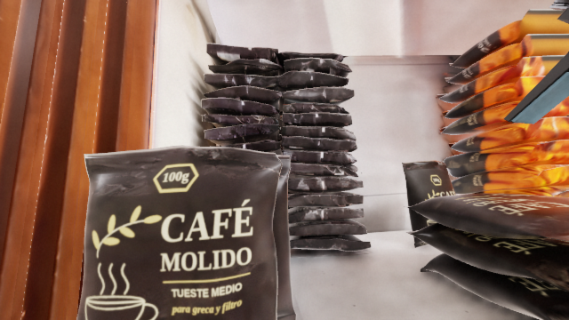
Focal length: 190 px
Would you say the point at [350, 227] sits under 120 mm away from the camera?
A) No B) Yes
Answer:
A)
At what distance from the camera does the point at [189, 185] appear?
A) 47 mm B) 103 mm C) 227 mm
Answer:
B)
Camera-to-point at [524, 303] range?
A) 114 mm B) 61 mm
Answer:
A)
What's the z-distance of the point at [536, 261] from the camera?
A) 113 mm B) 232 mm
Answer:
A)
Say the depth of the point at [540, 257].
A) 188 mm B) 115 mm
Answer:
B)
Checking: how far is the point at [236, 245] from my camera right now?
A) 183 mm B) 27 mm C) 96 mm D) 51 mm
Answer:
C)
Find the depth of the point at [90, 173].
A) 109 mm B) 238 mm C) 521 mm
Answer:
A)
